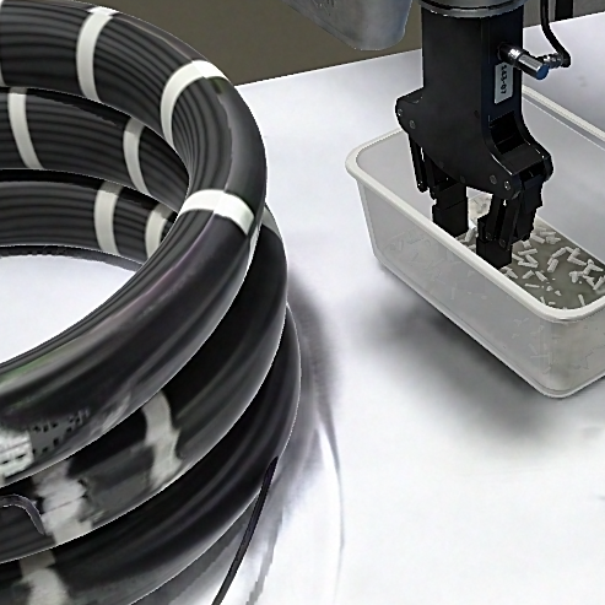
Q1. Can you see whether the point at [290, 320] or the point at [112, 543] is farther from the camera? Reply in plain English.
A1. Farther: the point at [290, 320]

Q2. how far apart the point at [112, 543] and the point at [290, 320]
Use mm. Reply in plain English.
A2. Around 157mm.

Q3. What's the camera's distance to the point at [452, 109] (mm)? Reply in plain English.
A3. Approximately 704mm.

